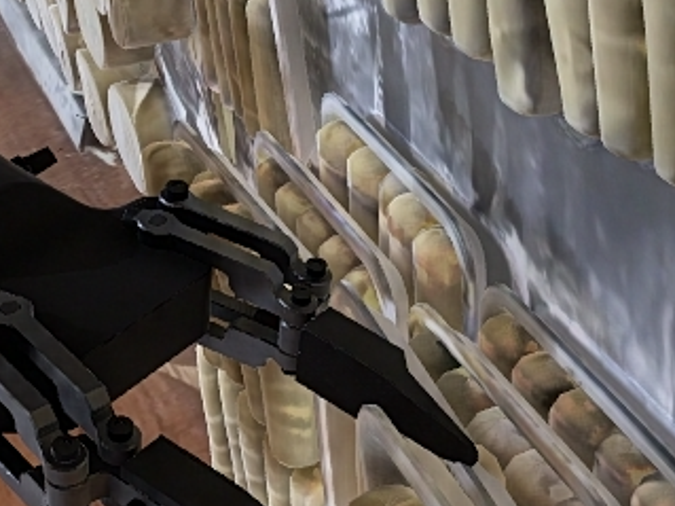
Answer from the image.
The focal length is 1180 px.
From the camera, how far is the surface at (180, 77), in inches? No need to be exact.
34 inches.
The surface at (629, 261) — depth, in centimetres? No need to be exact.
35 centimetres.
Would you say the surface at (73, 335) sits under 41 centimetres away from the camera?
Yes.
